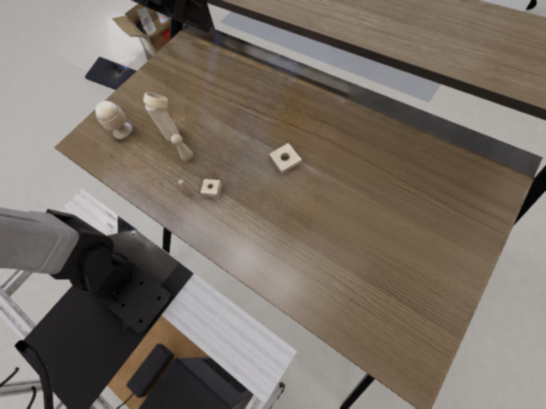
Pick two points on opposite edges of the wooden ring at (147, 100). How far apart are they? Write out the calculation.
Real size ≈ 3.9 cm
Edges: (144, 97), (167, 103)
Apparent size = √((167 − 144)² + (103 − 97)²) = 24 px
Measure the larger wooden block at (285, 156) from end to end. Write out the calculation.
Real size ≈ 4.3 cm
Edges: (275, 164), (295, 151)
Apparent size = √((295 − 275)² + (164 − 151)²) = 24 px
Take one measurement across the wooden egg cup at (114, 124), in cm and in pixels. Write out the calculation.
Real size ≈ 4.1 cm
Edges: (108, 129), (126, 117)
Apparent size = √((126 − 108)² + (129 − 117)²) = 22 px
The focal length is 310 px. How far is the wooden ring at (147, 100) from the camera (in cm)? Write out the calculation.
Depth = focal length × real size ÷ apparent size = 310 × 3.9 ÷ 24 = 50.4 cm
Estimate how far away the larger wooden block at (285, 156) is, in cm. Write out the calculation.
Depth = focal length × real size ÷ apparent size = 310 × 4.3 ÷ 24 = 55.5 cm
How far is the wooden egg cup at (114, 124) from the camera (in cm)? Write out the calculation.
Depth = focal length × real size ÷ apparent size = 310 × 4.1 ÷ 22 = 57.8 cm
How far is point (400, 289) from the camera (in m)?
0.459
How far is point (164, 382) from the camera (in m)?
0.667
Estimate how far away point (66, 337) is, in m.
0.487
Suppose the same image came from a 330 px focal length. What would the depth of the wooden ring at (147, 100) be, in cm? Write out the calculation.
Depth = focal length × real size ÷ apparent size = 330 × 3.9 ÷ 24 = 53.6 cm
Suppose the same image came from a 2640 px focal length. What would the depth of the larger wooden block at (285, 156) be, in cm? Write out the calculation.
Depth = focal length × real size ÷ apparent size = 2640 × 4.3 ÷ 24 = 473.0 cm
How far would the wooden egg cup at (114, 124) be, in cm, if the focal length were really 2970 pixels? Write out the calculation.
Depth = focal length × real size ÷ apparent size = 2970 × 4.1 ÷ 22 = 553.5 cm
